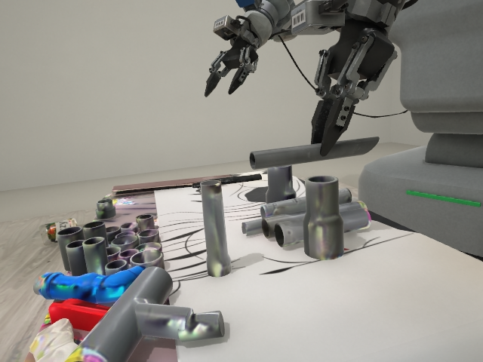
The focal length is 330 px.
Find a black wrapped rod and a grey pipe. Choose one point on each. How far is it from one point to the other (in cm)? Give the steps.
Black wrapped rod: pixel (223, 180), depth: about 70.2 cm
Grey pipe: pixel (343, 151), depth: about 36.8 cm
Gap in the image plane: about 15.4 cm
Depth gap = 70.2 - 36.8 = 33.4 cm
Distance = sqrt(gap in the image plane^2 + depth gap^2) = sqrt(15.4^2 + 33.4^2) = 36.8 cm
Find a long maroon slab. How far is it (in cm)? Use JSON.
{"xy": [115, 191], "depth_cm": 66.6}
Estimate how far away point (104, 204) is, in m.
0.535
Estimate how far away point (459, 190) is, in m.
0.743
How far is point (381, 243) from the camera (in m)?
0.379
